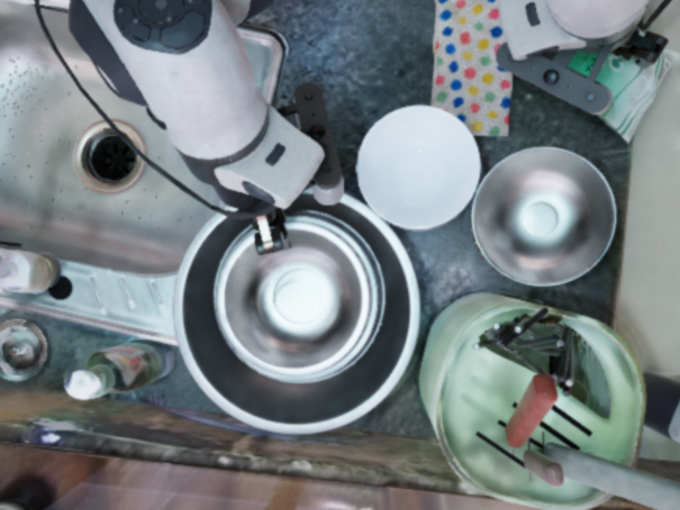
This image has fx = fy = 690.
shallower of the metal bowl at (x=356, y=351) and the grey handled utensil at (x=608, y=472)	grey handled utensil
the nested steel bowls at (x=277, y=300) observed depth (centimeters)	85
farther one between point (x=174, y=97) and point (x=457, y=351)	point (x=457, y=351)
Euclidean distance the nested steel bowls at (x=277, y=300) to the grey handled utensil at (x=608, y=472) (centimeters)	42
closer one (point (x=679, y=498), point (x=32, y=42))	point (x=679, y=498)
point (x=37, y=47) depth estimate (centimeters)	105
point (x=508, y=33) distance to camera (centimeters)	65
point (x=249, y=317) distance to camera (centimeters)	84
